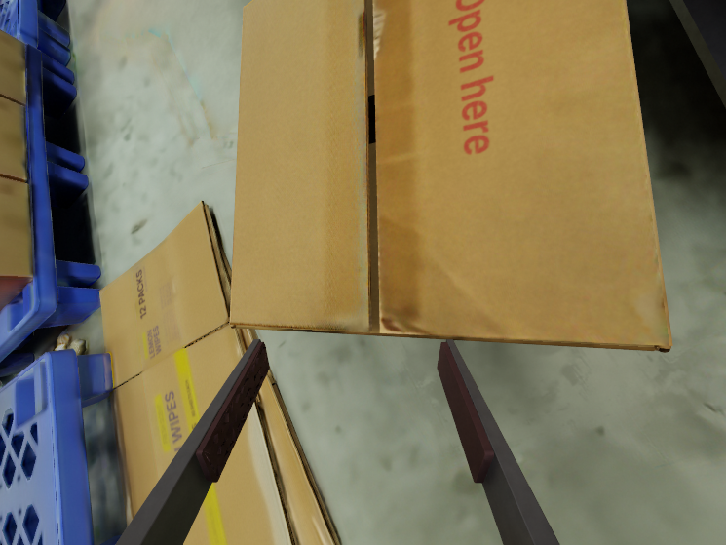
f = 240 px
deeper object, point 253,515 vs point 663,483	point 253,515
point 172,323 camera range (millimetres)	557
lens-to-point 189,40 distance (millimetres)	690
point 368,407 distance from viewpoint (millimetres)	390
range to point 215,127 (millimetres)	609
